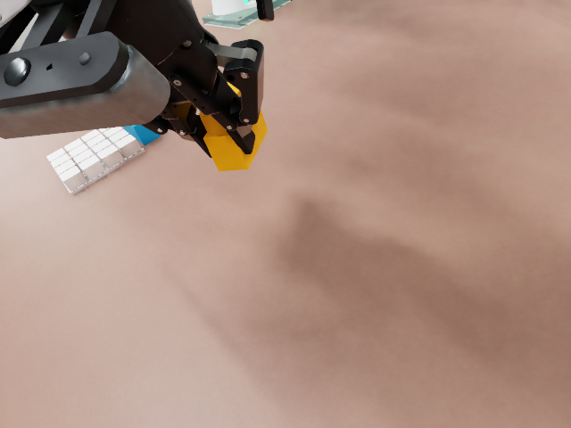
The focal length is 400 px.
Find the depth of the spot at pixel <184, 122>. Approximately 324 mm.
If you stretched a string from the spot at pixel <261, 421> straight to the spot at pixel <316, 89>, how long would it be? Approximately 503 mm.
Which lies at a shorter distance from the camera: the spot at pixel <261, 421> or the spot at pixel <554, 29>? The spot at pixel <261, 421>.
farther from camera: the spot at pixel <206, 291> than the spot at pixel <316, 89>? No.
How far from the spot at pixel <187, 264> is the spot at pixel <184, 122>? Approximately 165 mm.
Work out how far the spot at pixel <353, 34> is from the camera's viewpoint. Approximately 774 mm.
